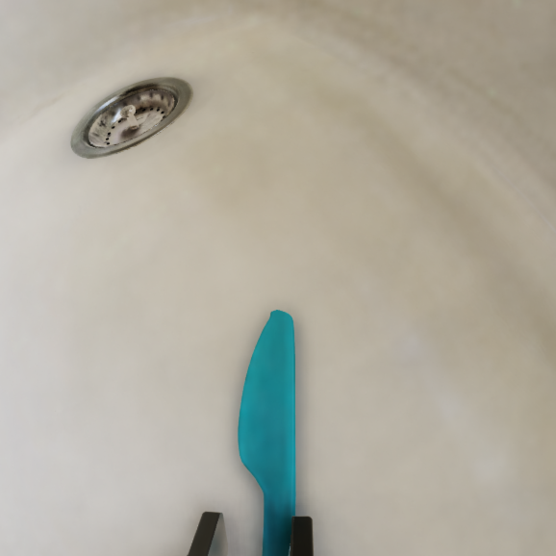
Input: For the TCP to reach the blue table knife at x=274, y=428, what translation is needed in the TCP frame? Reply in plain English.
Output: 5 mm to the right, 30 mm up and 28 mm forward to reach the blue table knife.
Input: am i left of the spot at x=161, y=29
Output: no
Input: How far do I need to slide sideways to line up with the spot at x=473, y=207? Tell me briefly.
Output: Best guess: 115 mm to the right.
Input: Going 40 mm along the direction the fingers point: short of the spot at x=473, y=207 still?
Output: yes
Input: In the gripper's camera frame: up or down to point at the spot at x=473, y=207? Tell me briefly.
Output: Camera frame says up.
